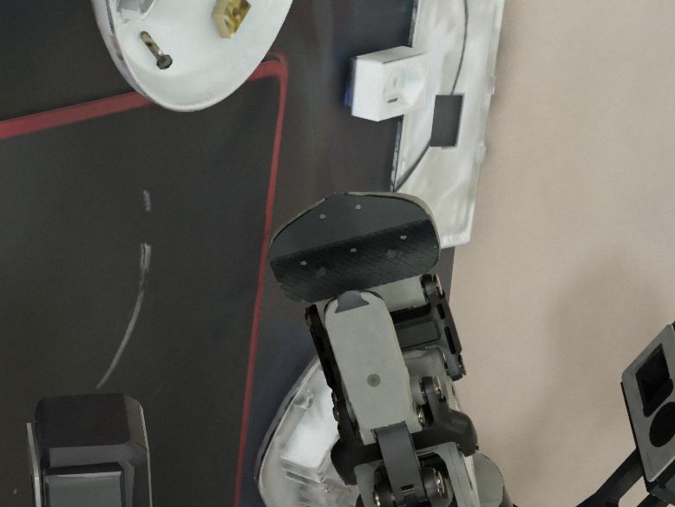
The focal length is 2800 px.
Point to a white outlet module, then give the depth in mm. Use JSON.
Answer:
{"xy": [371, 81], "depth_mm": 1157}

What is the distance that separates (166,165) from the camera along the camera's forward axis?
41.13 inches

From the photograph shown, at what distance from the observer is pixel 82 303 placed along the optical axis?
101.2 cm

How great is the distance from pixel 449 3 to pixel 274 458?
220 mm

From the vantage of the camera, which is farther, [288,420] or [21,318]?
[288,420]

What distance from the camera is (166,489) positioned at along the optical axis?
3.595 ft

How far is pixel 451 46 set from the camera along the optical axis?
124.4cm

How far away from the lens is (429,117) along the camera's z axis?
1.240 metres

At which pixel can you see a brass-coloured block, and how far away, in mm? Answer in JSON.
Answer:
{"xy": [225, 8], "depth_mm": 979}

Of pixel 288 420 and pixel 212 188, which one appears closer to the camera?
pixel 212 188

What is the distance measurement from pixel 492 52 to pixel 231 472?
25.3 centimetres

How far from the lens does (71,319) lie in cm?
100.8

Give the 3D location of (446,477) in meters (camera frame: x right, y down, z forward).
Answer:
(0.038, 0.078, 0.981)

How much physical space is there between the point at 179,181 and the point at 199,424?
0.108m

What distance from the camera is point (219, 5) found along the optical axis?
98.1cm

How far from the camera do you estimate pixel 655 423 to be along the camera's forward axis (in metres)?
0.981

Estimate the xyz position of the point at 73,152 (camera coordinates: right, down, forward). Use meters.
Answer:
(-0.093, -0.036, 0.986)

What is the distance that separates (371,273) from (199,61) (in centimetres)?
9.7

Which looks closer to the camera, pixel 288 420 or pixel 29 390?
pixel 29 390
